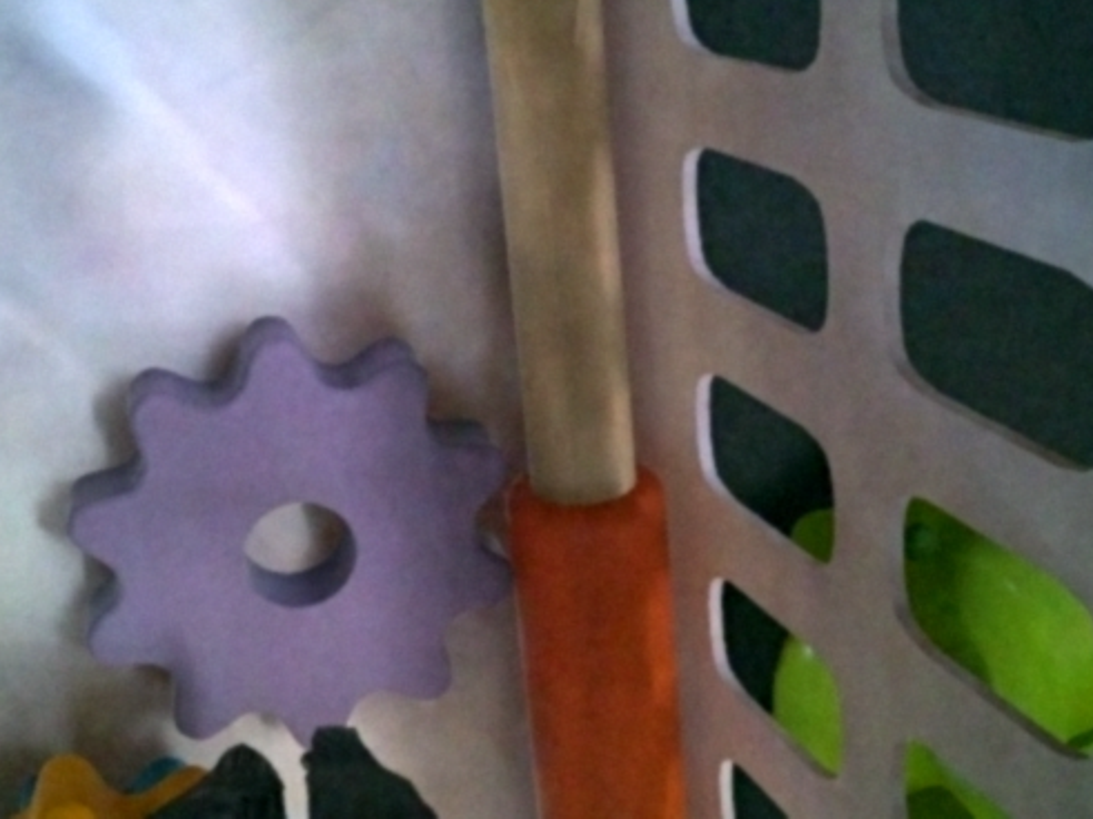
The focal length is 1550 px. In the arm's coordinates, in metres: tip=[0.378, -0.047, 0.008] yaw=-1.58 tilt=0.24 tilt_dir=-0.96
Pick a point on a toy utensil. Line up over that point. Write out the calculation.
Toy utensil: pixel (613, 624)
Going straight down, the gripper lands at: (270, 644)
Error right in the picture ~ 0.039 m
Error up in the picture ~ 0.002 m
Picture right, in the arm's axes = (cos(yaw), sin(yaw)) = (cos(-1.58), sin(-1.58)) = (-0.009, -1.000)
Picture up, in the arm's axes = (-sin(yaw), cos(yaw)) = (1.000, -0.009)
Move = error right * picture right + error up * picture up = 0.039 * (-0.009, -1.000) + 0.002 * (1.000, -0.009) = (0.002, -0.039) m
New position = tip + move = (0.378, -0.047) + (0.002, -0.039) = (0.380, -0.086) m
Length of the move = sqrt(0.002**2 + (-0.039)**2) = 0.039 m
Lined up to begin with (within 0.02 m)? 0.039 >= 0.02, so no
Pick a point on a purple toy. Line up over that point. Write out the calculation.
Purple toy: pixel (392, 461)
Going straight down, the gripper lands at: (270, 644)
Error right in the picture ~ 0.015 m
Error up in the picture ~ 0.021 m
Picture right, in the arm's axes = (cos(yaw), sin(yaw)) = (cos(-1.58), sin(-1.58)) = (-0.009, -1.000)
Picture up, in the arm's axes = (-sin(yaw), cos(yaw)) = (1.000, -0.009)
Move = error right * picture right + error up * picture up = 0.015 * (-0.009, -1.000) + 0.021 * (1.000, -0.009) = (0.021, -0.015) m
New position = tip + move = (0.378, -0.047) + (0.021, -0.015) = (0.399, -0.062) m
Length of the move = sqrt(0.021**2 + (-0.015)**2) = 0.026 m
Lined up to begin with (within 0.02 m)? 0.026 >= 0.02, so no
